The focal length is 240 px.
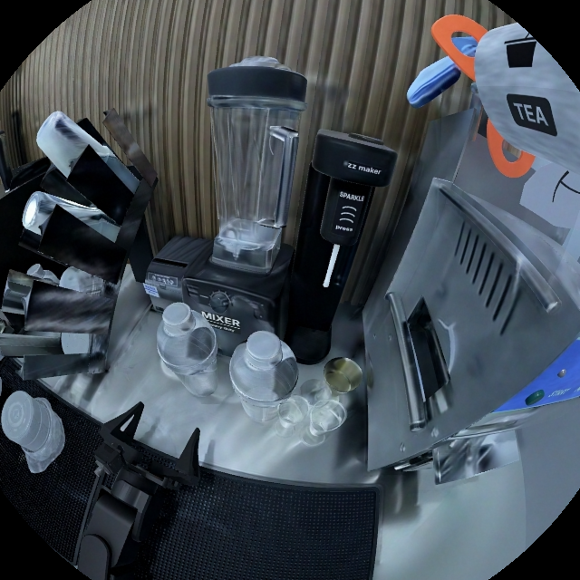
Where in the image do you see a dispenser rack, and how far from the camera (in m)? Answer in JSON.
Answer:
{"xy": [99, 181], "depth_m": 0.286}

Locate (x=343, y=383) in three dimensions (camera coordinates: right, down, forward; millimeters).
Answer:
(92, 163, 392)

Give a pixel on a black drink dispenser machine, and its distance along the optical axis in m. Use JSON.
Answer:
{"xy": [333, 238], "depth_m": 0.306}

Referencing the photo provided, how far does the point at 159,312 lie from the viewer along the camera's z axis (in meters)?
0.522

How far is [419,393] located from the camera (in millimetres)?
211

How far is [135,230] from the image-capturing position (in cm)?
42.4

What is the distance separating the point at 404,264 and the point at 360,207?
9.4 centimetres

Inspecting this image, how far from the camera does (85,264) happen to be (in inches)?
11.82

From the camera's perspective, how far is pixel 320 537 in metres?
0.221

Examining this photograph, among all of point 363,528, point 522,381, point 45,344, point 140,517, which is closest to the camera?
point 522,381

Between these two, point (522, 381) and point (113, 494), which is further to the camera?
point (113, 494)

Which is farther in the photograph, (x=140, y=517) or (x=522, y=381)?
(x=140, y=517)

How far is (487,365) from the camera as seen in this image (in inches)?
5.34

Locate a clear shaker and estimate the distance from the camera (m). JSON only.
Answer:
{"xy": [187, 350], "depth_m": 0.287}

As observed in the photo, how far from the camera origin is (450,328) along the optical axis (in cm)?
19.6

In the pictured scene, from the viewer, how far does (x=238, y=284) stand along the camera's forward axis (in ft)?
1.255

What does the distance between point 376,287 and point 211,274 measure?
0.311 metres

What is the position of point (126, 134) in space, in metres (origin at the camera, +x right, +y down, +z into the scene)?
(-0.295, -0.280, 0.302)

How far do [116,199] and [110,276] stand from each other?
145 mm

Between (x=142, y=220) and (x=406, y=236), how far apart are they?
52.5 centimetres
